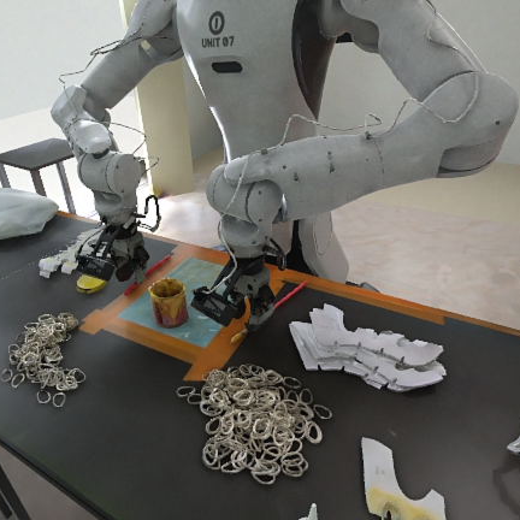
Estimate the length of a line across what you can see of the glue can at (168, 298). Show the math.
Actual size ≈ 9.9 cm
Opposite edges: (164, 278), (175, 328)
Apparent size = √((175 − 164)² + (328 − 278)²) = 51 px
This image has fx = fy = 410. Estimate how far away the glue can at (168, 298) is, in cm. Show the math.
Depth = focal length × actual size / apparent size = 410 × 9.9 / 51 = 79.6 cm
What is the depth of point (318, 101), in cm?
86.8
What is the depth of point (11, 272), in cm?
100.8
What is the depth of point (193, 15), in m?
0.769
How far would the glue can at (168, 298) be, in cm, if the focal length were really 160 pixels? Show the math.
Depth = focal length × actual size / apparent size = 160 × 9.9 / 51 = 31.1 cm
